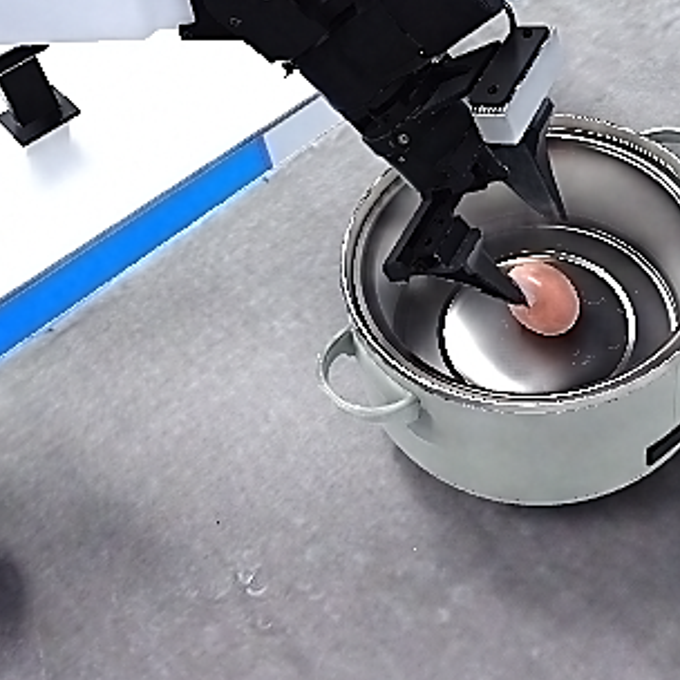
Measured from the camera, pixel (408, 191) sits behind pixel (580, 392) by five inches.
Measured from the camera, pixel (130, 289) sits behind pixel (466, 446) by ten inches.
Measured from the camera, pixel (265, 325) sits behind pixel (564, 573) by six inches.
